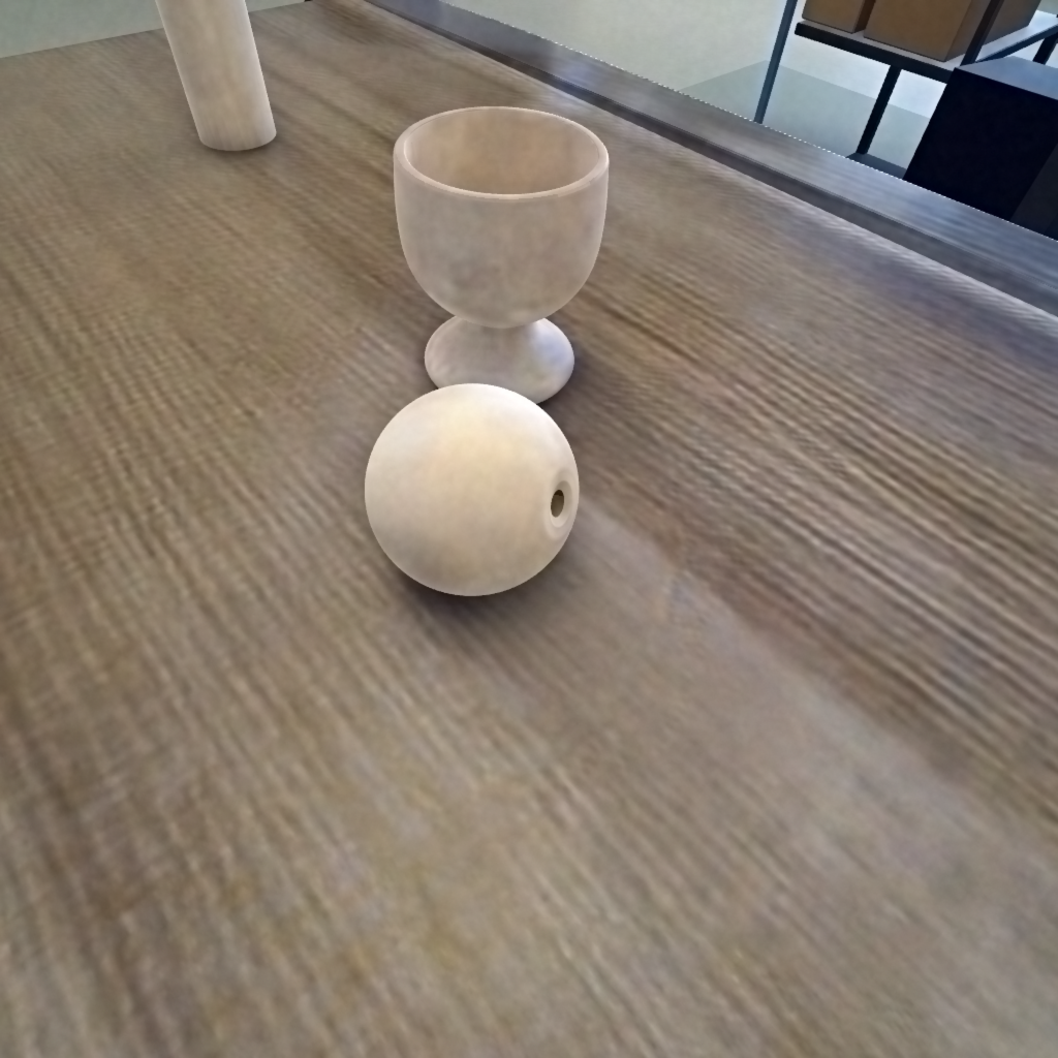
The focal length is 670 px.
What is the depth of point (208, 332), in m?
0.196
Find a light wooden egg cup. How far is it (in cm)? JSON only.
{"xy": [510, 216], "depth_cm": 13.4}
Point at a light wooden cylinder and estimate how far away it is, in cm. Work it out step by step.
Location: (215, 72)
Edge pixels: (180, 80), (259, 60)
Span in pixels = √((259 − 180)² + (80 − 60)²) = 81 px
True span ≈ 3.0 cm
Depth = focal length × true span ÷ span in pixels = 670 × 3.0 ÷ 81 = 24.8 cm
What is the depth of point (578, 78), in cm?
32.2
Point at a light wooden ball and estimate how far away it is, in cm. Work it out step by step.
Location: (514, 483)
Edge pixels: (364, 489), (578, 489)
Span in pixels = 578 − 364 = 214 px
True span ≈ 4.0 cm
Depth = focal length × true span ÷ span in pixels = 670 × 4.0 ÷ 214 = 12.5 cm
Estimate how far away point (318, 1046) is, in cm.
9.6
